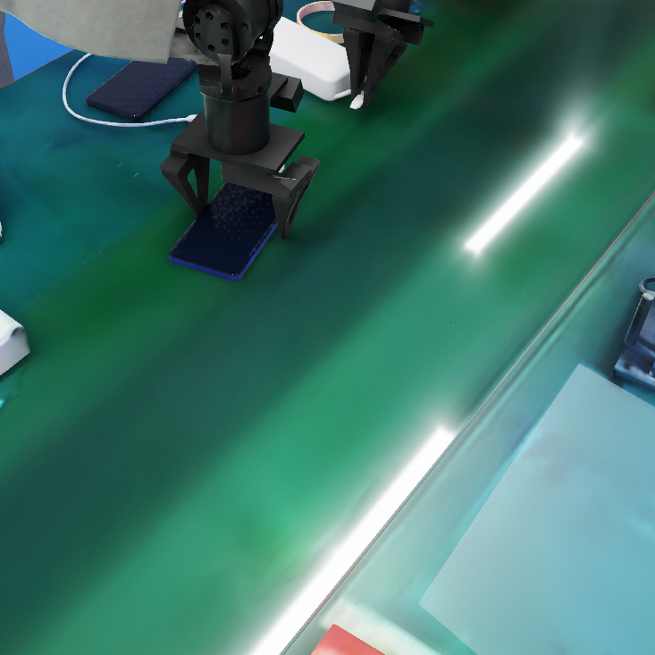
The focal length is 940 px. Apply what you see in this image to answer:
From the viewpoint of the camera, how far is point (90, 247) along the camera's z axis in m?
0.892

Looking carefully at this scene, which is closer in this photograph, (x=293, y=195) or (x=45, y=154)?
(x=293, y=195)

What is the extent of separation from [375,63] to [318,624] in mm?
617

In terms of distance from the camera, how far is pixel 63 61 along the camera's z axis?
3.673 feet

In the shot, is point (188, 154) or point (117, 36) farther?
point (188, 154)

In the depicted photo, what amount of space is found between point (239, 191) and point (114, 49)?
0.765ft

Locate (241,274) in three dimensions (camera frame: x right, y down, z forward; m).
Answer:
(-0.079, -0.049, 0.869)

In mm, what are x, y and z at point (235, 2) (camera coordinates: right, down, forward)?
(-71, -250, 729)

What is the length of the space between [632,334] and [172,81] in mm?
593

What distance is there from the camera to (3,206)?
3.049 feet

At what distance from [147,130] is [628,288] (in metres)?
0.532

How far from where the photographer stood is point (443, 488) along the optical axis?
717 millimetres

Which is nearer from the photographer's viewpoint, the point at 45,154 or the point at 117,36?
the point at 117,36

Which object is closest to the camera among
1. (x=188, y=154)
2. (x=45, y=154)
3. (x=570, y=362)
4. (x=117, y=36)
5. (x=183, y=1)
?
(x=117, y=36)

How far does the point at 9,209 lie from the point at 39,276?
0.350ft

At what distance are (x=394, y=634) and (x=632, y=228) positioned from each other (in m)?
0.512

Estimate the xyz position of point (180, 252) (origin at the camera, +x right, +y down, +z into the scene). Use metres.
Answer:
(-0.137, -0.070, 0.881)

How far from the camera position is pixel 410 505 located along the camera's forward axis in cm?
70.5

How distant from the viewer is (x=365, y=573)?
66.3cm

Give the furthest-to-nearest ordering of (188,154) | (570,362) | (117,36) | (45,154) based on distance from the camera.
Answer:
(45,154), (188,154), (570,362), (117,36)

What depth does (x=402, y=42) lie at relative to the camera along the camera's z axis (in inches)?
40.46

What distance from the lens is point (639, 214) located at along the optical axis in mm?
962

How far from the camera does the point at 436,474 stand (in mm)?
726
